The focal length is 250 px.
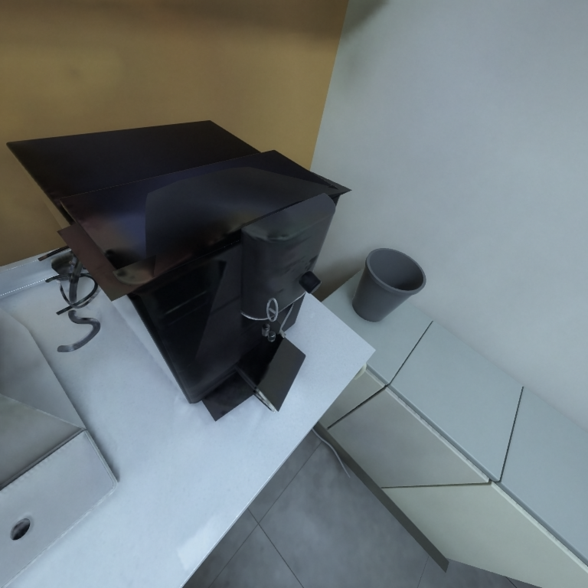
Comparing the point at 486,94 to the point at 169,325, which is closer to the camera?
the point at 169,325

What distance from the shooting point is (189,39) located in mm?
465

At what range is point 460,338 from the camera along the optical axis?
0.90 meters

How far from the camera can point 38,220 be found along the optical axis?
474 mm

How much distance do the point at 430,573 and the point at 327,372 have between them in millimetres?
1158

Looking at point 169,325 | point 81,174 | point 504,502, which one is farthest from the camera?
point 504,502

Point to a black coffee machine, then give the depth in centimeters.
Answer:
[241, 276], 27.2 centimeters

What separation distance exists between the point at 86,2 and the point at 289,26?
42.6 centimetres

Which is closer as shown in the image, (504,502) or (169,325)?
(169,325)

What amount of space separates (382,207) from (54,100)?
837 millimetres

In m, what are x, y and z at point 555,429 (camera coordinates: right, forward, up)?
(0.778, 0.730, -0.402)

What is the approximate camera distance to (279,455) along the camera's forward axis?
410mm

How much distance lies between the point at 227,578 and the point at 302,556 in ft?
0.90

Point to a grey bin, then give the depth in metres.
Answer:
(374,296), 0.752 metres

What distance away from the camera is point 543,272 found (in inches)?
25.40

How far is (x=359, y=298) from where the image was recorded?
32.33 inches

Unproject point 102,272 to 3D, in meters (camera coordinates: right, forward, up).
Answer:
(-0.149, 0.191, 0.017)

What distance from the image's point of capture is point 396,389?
28.26 inches

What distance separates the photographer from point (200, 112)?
1.842 ft

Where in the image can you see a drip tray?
(56, 485)
